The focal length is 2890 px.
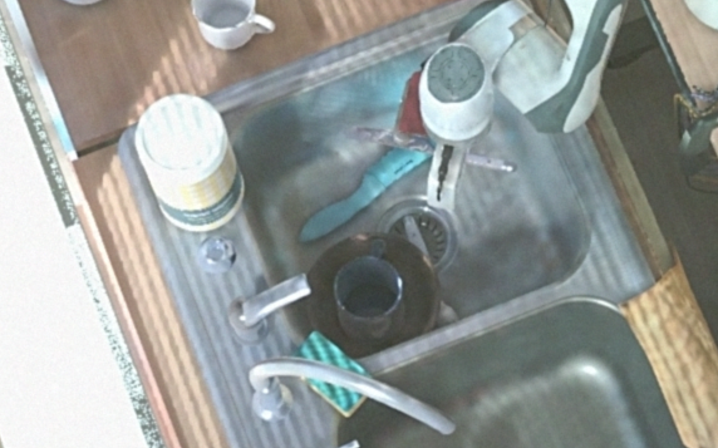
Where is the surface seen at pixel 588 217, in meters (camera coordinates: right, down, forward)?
(0.284, -0.008, 3.588)

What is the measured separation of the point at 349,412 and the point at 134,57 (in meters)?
0.554

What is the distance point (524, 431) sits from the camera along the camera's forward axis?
3702 mm

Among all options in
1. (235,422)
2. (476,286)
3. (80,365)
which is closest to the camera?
(80,365)

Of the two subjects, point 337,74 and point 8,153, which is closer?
point 8,153

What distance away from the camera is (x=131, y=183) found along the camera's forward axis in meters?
3.644

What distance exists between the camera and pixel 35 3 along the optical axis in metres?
3.728

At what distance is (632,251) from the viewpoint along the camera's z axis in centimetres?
356.5

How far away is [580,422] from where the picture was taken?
3.700m

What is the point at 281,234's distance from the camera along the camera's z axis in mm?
3803

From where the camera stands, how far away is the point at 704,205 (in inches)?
179.39

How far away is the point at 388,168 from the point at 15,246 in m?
1.955

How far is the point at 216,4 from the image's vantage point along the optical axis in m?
3.703

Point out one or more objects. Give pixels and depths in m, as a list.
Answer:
- tan curved strip (696, 368): 3.505 m
- cylindrical canister (195, 154): 3.432 m
- dark mug (367, 301): 3.758 m

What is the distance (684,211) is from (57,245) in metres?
2.768

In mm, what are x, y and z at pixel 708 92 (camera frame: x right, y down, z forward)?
(457, -172, 3776)

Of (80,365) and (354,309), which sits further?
(354,309)

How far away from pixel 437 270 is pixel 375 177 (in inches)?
5.88
